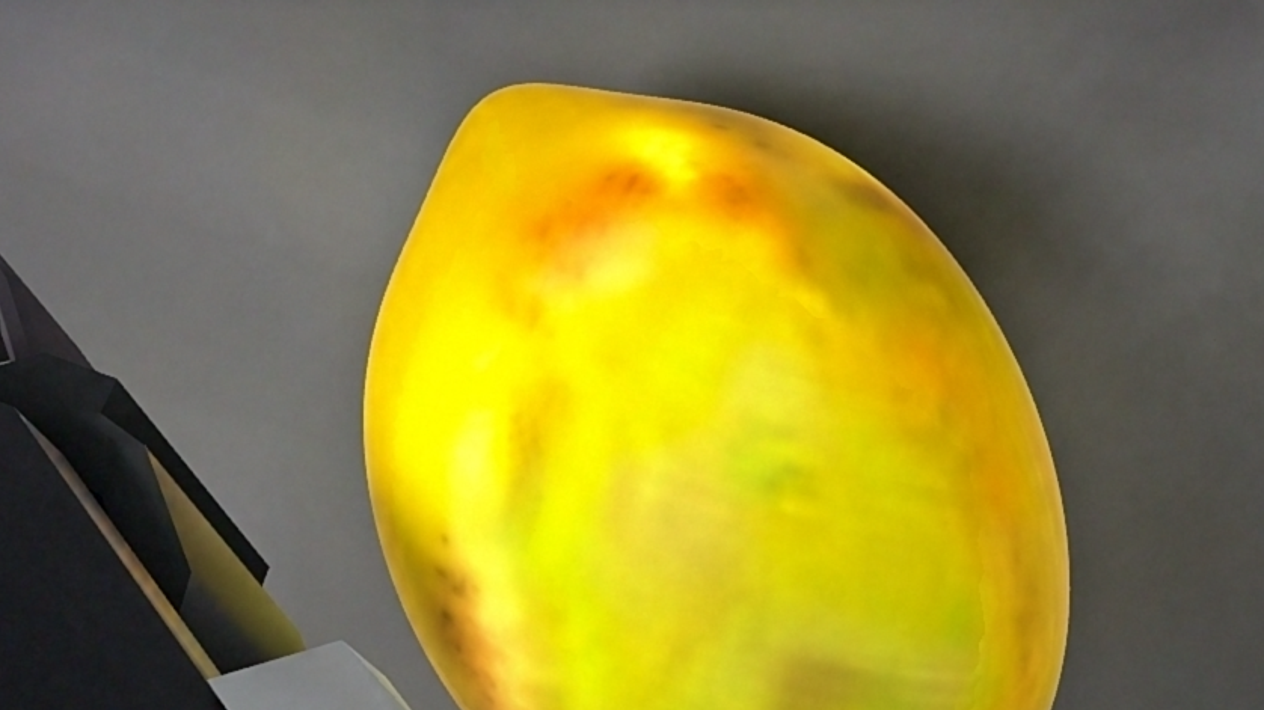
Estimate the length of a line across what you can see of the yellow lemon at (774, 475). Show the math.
True size ≈ 6.3 cm
Opposite edges: (366, 475), (1055, 475)
Size in pixels = 1055 − 366 = 689 px
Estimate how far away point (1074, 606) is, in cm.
20.5
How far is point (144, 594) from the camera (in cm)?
3.9
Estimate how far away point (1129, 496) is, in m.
0.20
